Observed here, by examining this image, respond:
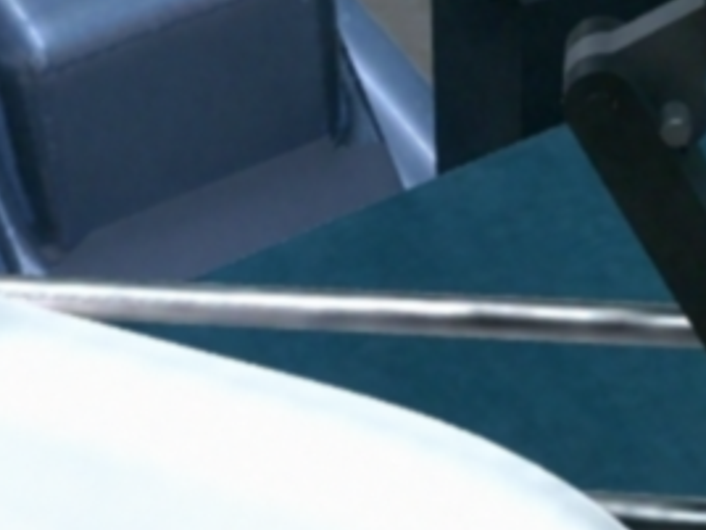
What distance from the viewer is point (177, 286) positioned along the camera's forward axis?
47.4cm

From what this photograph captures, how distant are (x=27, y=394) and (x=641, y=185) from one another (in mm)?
136

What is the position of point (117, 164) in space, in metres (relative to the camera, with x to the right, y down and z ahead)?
(-0.135, -0.057, 1.141)

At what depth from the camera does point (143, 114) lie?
44.32 inches

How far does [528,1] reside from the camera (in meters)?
1.109

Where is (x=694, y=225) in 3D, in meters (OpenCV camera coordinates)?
(0.055, -0.006, 0.324)

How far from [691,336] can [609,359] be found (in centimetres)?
46.9

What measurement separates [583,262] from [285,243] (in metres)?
0.147

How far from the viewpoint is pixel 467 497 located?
0.406 meters

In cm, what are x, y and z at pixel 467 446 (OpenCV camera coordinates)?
(2.4, 3.9, 42.3)

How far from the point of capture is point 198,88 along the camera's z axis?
3.718ft

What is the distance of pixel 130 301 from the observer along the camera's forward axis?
47.3 centimetres

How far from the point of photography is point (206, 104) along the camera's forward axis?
1.144 meters

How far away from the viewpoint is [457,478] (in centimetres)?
41.1

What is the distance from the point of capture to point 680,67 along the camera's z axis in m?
0.320
